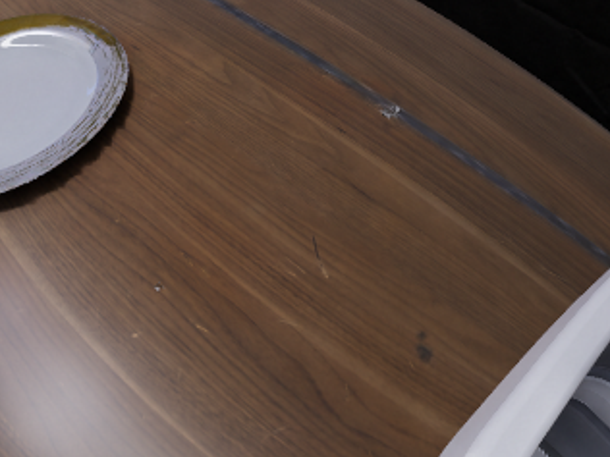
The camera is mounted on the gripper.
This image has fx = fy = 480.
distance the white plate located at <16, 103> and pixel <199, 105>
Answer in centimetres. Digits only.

18.5

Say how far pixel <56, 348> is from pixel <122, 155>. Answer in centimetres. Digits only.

17.0

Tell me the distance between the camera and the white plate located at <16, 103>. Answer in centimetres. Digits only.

39.8

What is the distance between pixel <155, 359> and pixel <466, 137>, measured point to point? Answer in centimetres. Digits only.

37.6

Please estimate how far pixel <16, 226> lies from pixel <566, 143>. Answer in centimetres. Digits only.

59.3

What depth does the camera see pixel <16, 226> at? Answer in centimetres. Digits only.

33.2

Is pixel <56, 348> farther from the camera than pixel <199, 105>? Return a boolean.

False

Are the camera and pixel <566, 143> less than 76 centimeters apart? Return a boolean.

True

